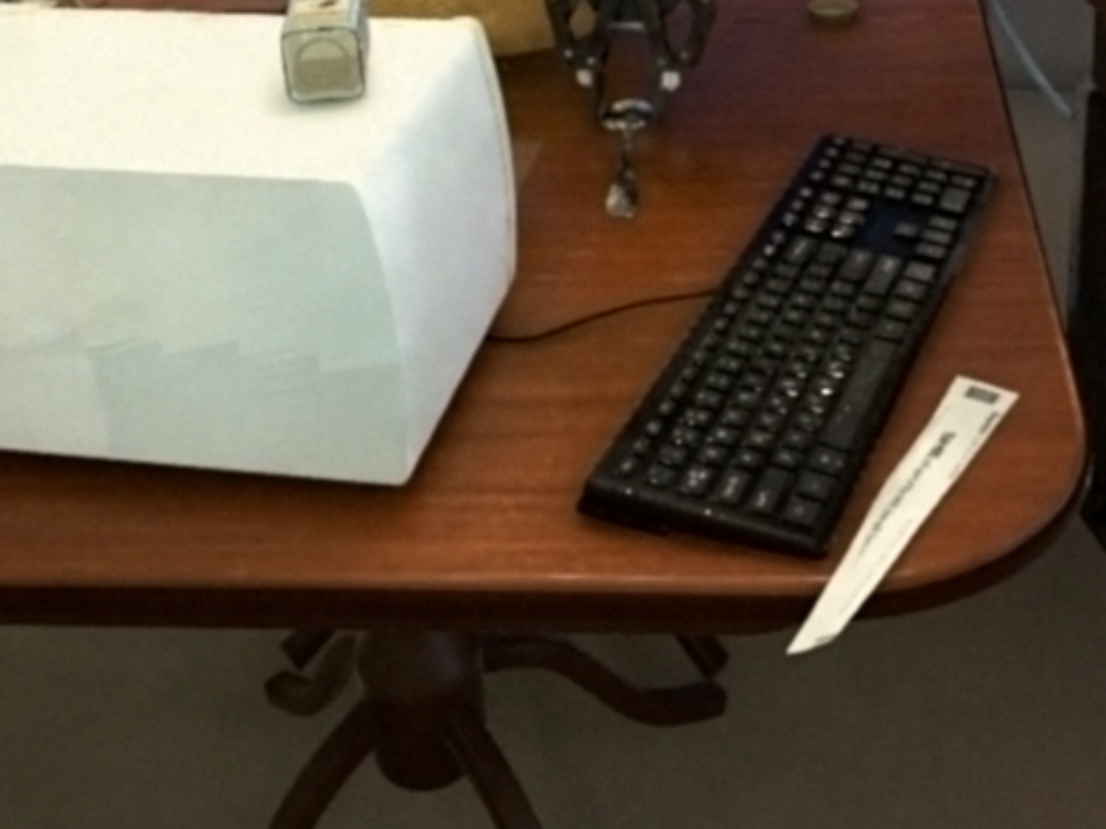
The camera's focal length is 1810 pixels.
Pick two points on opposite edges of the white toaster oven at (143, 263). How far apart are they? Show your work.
Actual size ≈ 27.7 cm
Edges: (138, 461), (151, 12)
Apparent size = √((151 − 138)² + (461 − 12)²) = 449 px
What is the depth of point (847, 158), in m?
1.287
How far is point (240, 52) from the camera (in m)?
1.058
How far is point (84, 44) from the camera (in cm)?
108.4
